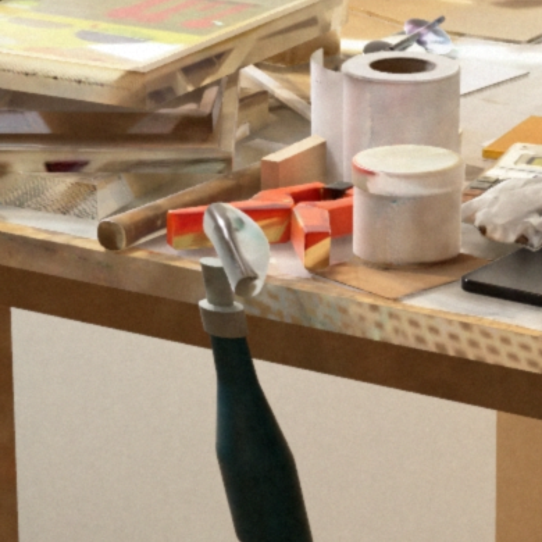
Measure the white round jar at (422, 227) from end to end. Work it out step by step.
True span ≈ 7.2 cm
Edges: (352, 227), (461, 227)
Apparent span = 461 - 352 = 109 px
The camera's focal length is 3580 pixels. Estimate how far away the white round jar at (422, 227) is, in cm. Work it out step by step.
Distance from the camera = focal length * true span / apparent span = 3580 * 7.2 / 109 = 236.5 cm
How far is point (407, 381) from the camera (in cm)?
244.0
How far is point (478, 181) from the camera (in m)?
2.523
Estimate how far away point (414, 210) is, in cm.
235.1
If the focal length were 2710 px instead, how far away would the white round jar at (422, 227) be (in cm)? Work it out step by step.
Distance from the camera = focal length * true span / apparent span = 2710 * 7.2 / 109 = 179.0 cm
